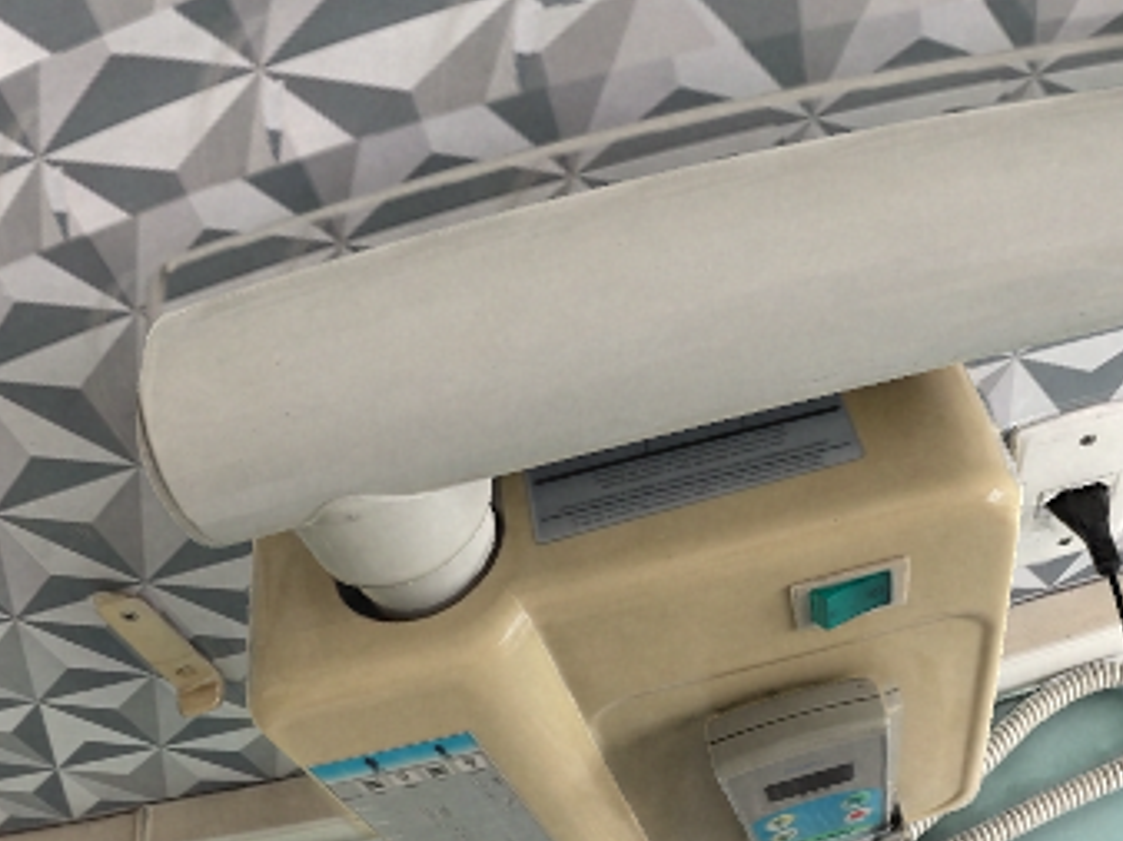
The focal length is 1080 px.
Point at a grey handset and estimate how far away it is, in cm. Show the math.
Position in the image: (832, 786)
Endpoints: (734, 809), (887, 765)
Size in pixels = sqrt((887 - 734)**2 + (809 - 765)**2) = 159 px
Actual size ~ 5.8 cm
Depth = focal length * actual size / size in pixels = 1080 * 5.8 / 159 = 39.4 cm
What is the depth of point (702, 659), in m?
0.35
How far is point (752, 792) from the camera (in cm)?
37.6
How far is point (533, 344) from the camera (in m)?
0.25
